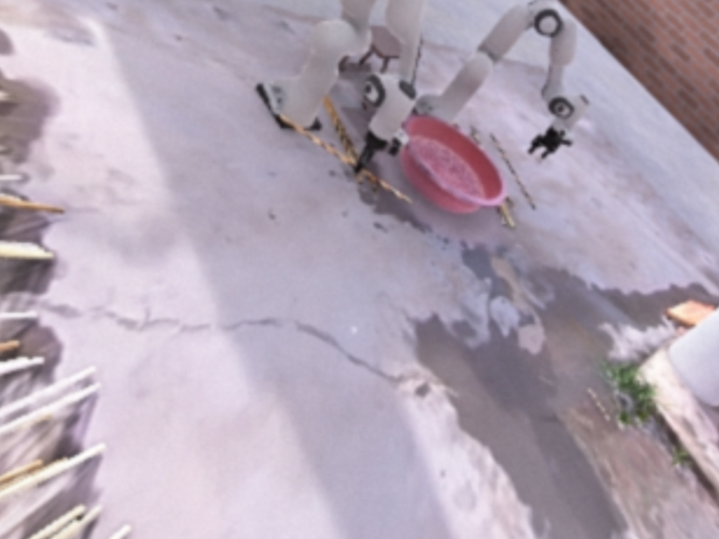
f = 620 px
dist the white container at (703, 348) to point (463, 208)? 1.07 m
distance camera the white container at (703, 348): 2.31 m
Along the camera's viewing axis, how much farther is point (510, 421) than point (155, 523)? 0.63 m
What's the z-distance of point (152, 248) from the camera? 1.53 m
